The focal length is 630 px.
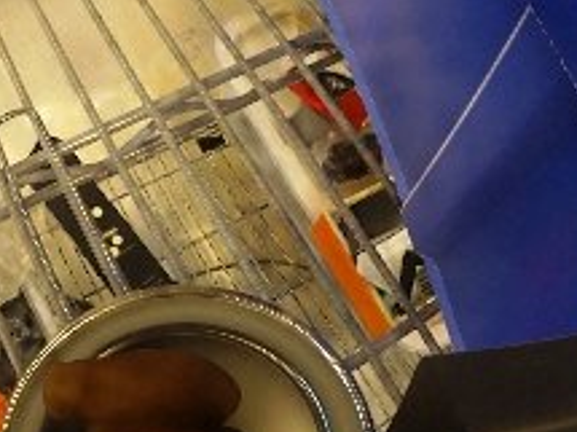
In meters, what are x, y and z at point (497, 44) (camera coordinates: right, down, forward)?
(0.048, -0.037, 0.133)

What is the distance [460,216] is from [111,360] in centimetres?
9.8

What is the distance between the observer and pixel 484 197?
6.10 inches

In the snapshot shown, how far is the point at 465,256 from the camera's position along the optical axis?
0.180m

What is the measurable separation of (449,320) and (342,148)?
0.492 meters

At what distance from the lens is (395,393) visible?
7.76 inches

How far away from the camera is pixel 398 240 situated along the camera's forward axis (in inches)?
23.64

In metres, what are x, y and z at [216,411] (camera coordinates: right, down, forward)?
(-0.016, 0.047, 0.145)

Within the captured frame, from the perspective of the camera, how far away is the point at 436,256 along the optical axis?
0.200 m

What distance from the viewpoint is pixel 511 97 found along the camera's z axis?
0.410 feet

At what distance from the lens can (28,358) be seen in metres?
0.689

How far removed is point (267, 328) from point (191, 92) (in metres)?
0.095

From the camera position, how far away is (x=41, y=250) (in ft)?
0.540

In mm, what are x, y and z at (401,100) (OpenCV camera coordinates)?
(37, -36, 197)

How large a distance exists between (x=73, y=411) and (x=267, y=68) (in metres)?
0.651

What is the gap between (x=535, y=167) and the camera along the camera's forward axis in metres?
0.133
